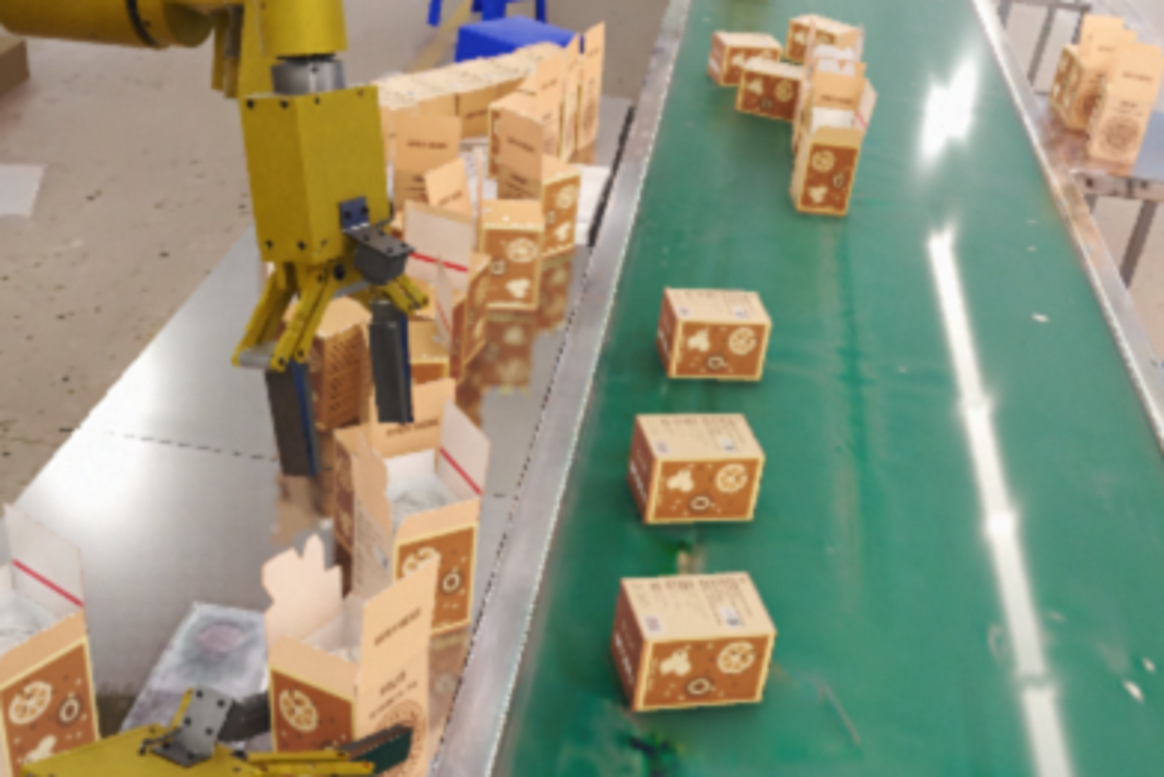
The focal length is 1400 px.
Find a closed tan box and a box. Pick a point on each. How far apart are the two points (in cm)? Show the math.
Closed tan box: at (718, 662), depth ~ 104.8 cm
Box: at (379, 638), depth ~ 84.0 cm
Offset across the image ~ 22.2 cm
Depth offset = 104.8 - 84.0 = 20.8 cm
Distance = sqrt(offset across the image**2 + depth offset**2) = sqrt(22.2**2 + 20.8**2) = 30.4 cm
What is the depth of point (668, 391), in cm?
147.9
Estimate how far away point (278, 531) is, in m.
1.196
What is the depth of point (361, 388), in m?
1.327
